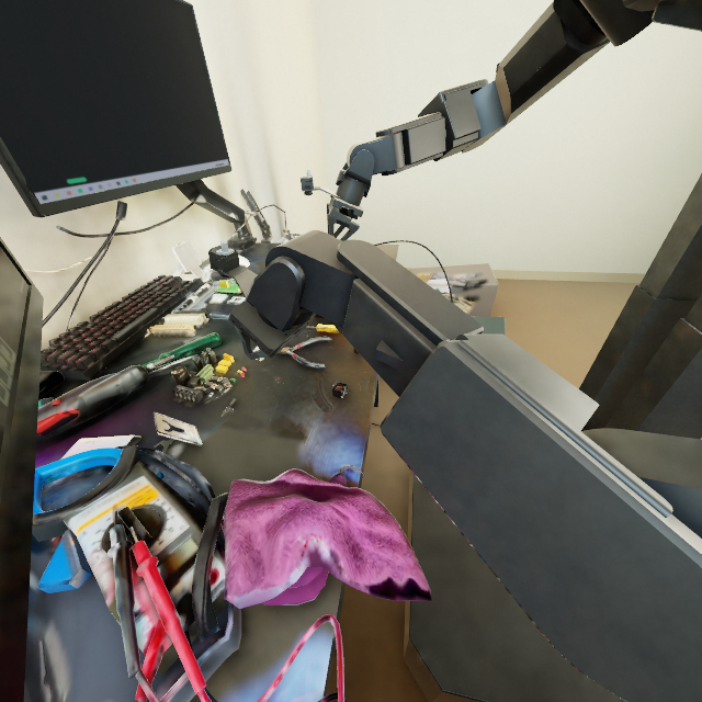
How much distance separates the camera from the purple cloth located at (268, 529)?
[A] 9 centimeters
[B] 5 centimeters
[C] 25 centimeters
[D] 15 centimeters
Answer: [C] 25 centimeters
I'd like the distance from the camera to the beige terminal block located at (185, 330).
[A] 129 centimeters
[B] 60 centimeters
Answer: [B] 60 centimeters
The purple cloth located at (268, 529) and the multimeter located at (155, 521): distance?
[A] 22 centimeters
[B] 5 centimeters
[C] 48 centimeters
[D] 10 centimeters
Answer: [D] 10 centimeters
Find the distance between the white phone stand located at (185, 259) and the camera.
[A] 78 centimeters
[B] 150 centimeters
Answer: [A] 78 centimeters
